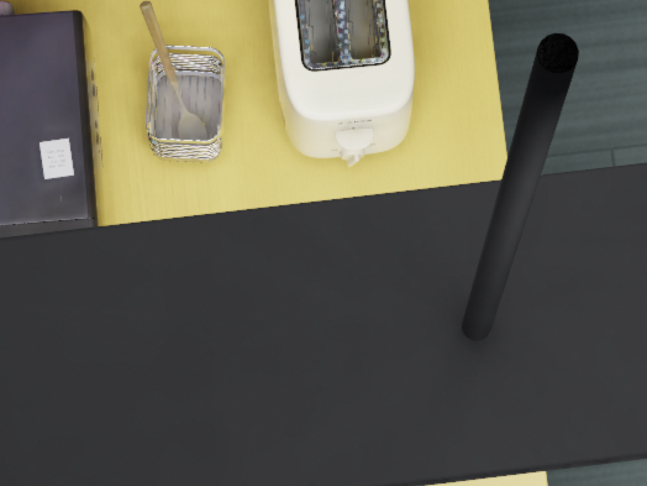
<question>Depth-wise, which is further back, the spot at x=158, y=273 or the wooden handled utensil at x=192, y=127? Reply in plain English.</question>
<answer>The wooden handled utensil at x=192, y=127, it's more distant.</answer>
<question>distance camera the spot at x=494, y=268
Reply in plain English.</question>
<answer>About 5.2 feet from the camera.</answer>
<question>What's the z-distance of the spot at x=493, y=136 from the camera? Reply in plain English.</question>
<answer>11.2 feet or so.</answer>
<question>How far does the spot at x=622, y=271 lie from the point of view of this shot? Reply in plain English.</question>
<answer>It's about 5.8 feet away.</answer>
<question>How far back from the lens is the spot at x=375, y=165? Reply in plain English.</question>
<answer>It's about 11.1 feet away.</answer>
<question>As seen in the photo, which lies farther from the camera: the spot at x=578, y=455 or the spot at x=472, y=77? Reply in plain English.</question>
<answer>The farther one is the spot at x=472, y=77.</answer>
